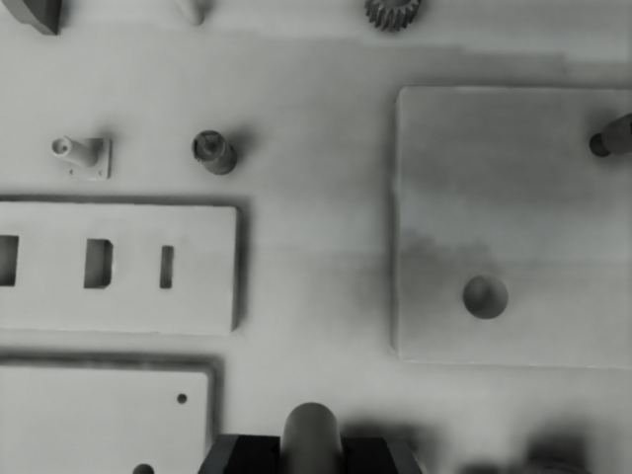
Straight-line distance, the stepped grey cylinder seen at (x=209, y=146) to the surface at (x=551, y=465)?
approx 179 millimetres

distance camera the stepped grey cylinder seen at (x=209, y=146)
Somewhere near 119 millimetres.

Along the viewing direction, how far away is the surface at (x=529, y=220)?
I'd estimate 120 millimetres.

Calculate the distance from the surface at (x=204, y=439) to the surface at (x=7, y=414).
Roughly 78 millimetres in a straight line.

Distance of the surface at (x=403, y=273) from the lens?
Looks like 120 millimetres.

Based on this photo, what's the distance between the surface at (x=529, y=220) and the surface at (x=568, y=23)?
My estimate is 93 millimetres.

